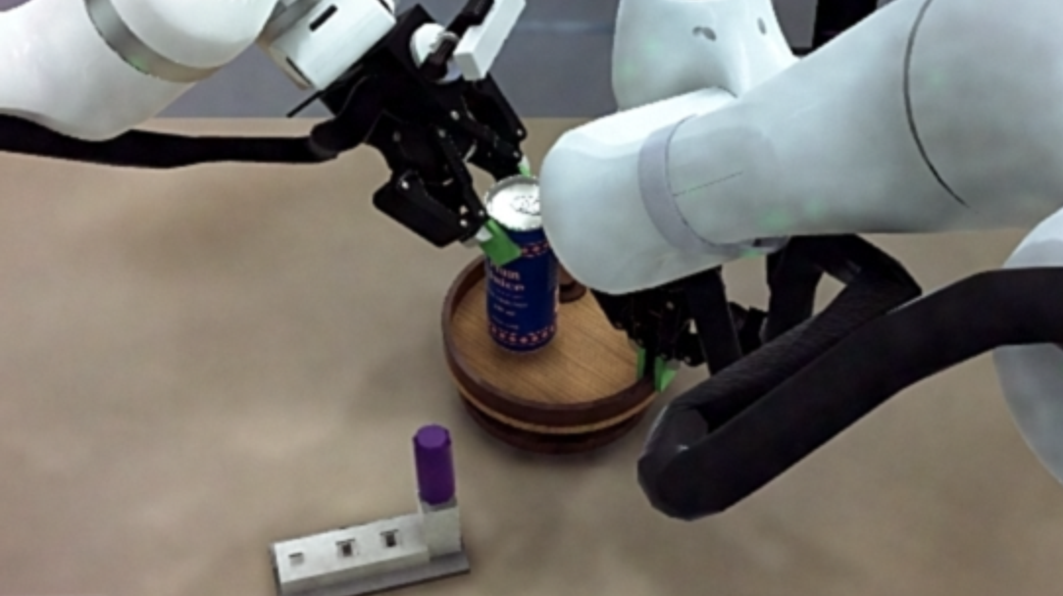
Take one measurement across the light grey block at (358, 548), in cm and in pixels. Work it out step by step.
Real size ≈ 12.7 cm
Edges: (273, 568), (458, 526)
Apparent size = √((458 − 273)² + (568 − 526)²) = 190 px
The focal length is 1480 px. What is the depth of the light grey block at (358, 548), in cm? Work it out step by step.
Depth = focal length × real size / apparent size = 1480 × 12.7 / 190 = 98.9 cm
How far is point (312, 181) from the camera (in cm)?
128.9
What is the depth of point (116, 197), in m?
1.26
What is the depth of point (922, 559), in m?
1.05
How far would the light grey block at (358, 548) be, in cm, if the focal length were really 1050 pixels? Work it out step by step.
Depth = focal length × real size / apparent size = 1050 × 12.7 / 190 = 70.2 cm
